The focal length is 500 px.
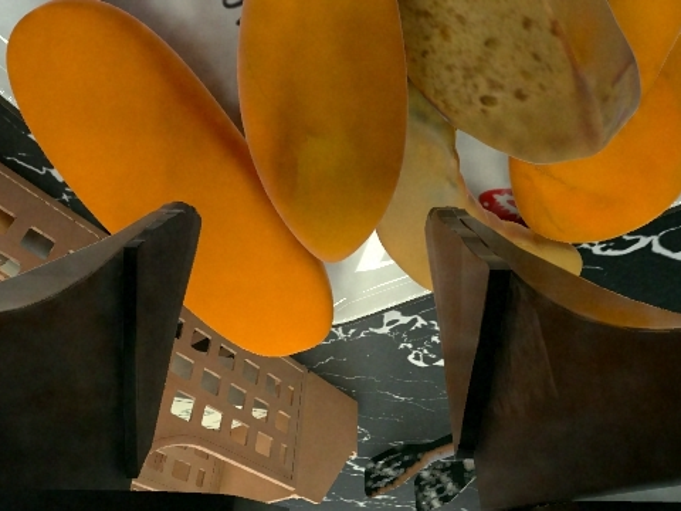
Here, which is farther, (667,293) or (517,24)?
(667,293)

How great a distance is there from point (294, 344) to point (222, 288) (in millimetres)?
58

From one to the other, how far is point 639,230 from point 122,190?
25.0cm

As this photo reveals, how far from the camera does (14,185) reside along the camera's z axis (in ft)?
0.81

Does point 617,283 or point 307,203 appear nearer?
point 307,203

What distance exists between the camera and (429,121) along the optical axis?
18.4 cm

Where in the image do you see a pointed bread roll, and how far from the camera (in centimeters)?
[305,80], 13.6 centimeters

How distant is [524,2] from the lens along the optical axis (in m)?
0.12

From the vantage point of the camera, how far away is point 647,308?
0.246 feet

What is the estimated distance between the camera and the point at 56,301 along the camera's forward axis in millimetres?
78

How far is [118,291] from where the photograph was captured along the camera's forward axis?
0.10 m

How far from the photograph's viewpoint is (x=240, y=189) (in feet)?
0.64

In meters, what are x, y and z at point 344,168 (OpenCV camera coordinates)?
(0.001, -0.027, 0.152)

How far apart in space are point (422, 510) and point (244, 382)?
281 millimetres

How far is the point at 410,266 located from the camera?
0.22 metres

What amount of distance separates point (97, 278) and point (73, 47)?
0.10 metres

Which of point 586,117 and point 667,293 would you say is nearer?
point 586,117

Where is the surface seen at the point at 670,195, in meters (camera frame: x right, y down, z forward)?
(0.126, -0.023, 0.190)
